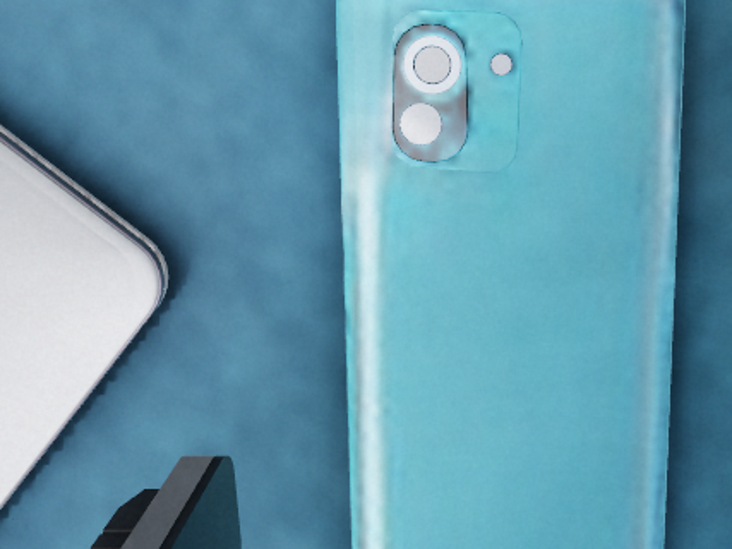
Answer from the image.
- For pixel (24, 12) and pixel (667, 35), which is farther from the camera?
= pixel (24, 12)
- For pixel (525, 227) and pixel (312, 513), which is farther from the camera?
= pixel (312, 513)
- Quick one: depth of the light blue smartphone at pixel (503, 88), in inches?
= 8.0
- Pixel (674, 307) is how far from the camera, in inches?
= 8.4
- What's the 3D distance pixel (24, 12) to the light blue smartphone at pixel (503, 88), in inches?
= 4.3
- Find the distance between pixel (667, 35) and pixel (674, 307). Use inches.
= 2.5
